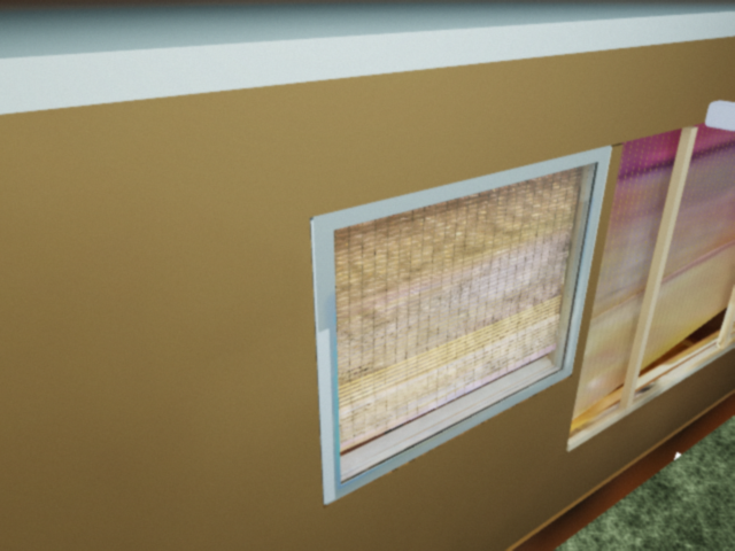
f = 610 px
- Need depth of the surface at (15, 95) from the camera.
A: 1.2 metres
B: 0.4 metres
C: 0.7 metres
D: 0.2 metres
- A
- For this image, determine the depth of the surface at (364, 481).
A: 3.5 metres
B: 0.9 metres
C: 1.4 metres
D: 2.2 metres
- D
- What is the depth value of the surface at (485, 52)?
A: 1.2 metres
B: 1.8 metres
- B
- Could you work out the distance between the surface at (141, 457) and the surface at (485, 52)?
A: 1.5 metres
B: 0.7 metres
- A
